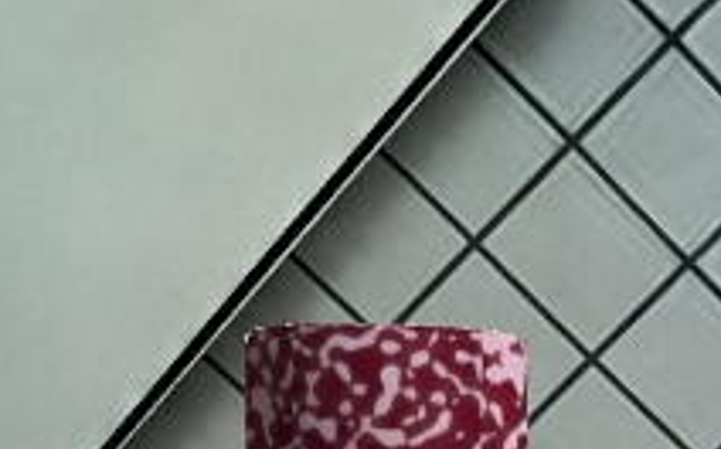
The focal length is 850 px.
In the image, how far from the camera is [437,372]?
5.79 inches

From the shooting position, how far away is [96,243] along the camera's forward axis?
0.775 ft

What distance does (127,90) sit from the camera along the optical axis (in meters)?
0.234

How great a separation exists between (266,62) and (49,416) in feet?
0.379

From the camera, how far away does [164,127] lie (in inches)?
9.22

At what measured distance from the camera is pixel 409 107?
23.1 centimetres

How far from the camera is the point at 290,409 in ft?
0.483

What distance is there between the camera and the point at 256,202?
0.234 m

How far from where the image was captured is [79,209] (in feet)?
0.774

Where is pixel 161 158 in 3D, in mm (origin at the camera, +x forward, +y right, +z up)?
(235, -53, 17)

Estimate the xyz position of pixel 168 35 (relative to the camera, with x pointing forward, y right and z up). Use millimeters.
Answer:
(233, -50, 48)

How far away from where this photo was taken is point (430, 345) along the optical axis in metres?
0.147

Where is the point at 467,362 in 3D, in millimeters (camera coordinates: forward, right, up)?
(145, 19, -24)
